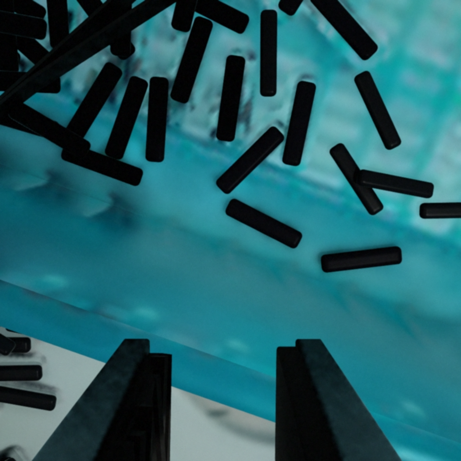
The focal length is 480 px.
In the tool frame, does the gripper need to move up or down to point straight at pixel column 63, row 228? up
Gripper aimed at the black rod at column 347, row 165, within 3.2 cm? no
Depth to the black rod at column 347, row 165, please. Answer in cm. ~15.3 cm
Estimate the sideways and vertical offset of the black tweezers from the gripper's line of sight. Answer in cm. left 3.4 cm / up 7.4 cm
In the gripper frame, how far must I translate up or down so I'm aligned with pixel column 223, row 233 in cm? up 1.4 cm
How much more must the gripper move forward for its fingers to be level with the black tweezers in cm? ~7.2 cm
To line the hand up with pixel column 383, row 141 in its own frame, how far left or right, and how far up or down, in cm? right 5.0 cm / up 4.4 cm
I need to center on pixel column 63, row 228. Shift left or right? left
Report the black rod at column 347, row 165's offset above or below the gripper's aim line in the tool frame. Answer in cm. up 3.6 cm
